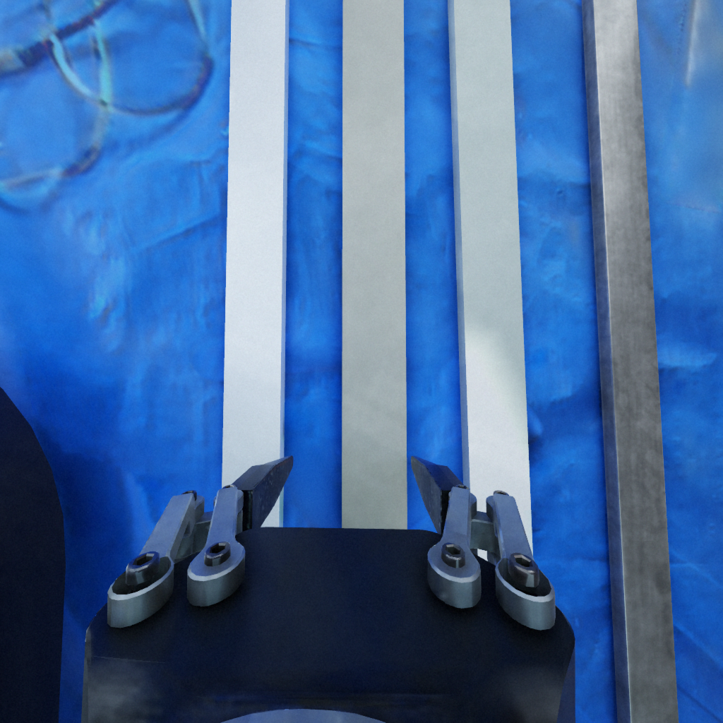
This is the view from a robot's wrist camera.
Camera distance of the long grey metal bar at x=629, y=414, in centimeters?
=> 19.5 cm
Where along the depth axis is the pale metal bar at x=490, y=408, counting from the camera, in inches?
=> 7.5 in
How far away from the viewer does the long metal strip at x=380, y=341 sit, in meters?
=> 0.191 m
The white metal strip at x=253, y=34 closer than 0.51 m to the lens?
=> Yes
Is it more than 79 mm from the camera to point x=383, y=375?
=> Yes
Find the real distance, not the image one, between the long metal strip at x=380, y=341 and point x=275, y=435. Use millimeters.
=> 112 mm
